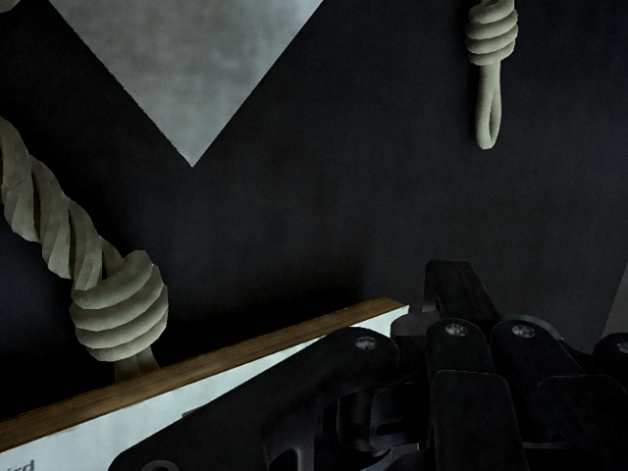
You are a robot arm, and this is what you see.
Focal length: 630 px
farther object (the beige rope near (112, 305) | the point at (534, 142)) = The point at (534, 142)
the beige rope near (112, 305) ↔ the point at (534, 142) distance = 21.6 cm
estimated depth of the point at (560, 283) = 34.7 cm
the point at (560, 283)–the point at (285, 18) distance = 25.2 cm
